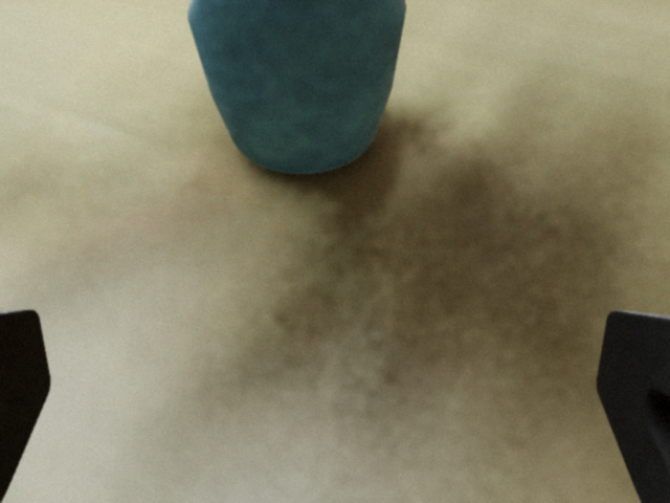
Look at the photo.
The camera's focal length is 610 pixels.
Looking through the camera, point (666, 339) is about 7.8 cm away.
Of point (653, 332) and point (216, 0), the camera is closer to point (653, 332).
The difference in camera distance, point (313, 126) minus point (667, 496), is 14.0 cm.
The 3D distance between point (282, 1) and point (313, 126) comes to 4.4 cm.
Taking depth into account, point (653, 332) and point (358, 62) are 14.7 cm apart.
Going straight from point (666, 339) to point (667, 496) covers 2.0 cm.
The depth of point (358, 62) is 20.4 cm.
